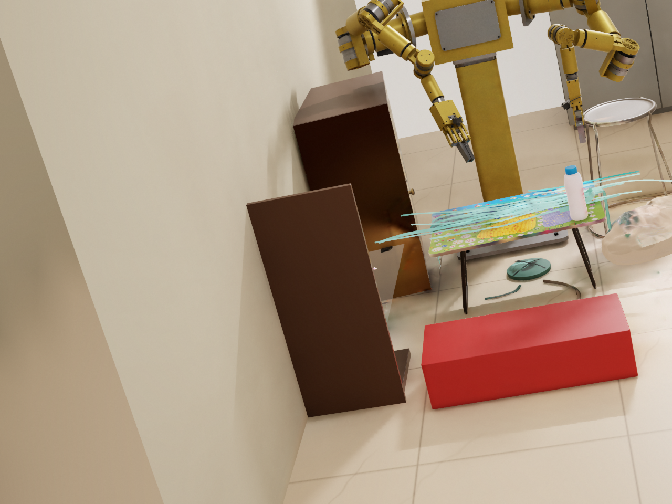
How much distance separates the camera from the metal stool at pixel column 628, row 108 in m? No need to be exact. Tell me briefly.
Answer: Somewhere near 4.6 m.
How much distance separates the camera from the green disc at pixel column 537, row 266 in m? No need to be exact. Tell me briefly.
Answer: Somewhere near 4.5 m.
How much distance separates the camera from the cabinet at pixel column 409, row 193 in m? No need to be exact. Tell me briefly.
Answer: Somewhere near 4.5 m.
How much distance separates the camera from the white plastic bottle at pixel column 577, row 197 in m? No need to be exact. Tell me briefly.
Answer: Somewhere near 4.1 m.
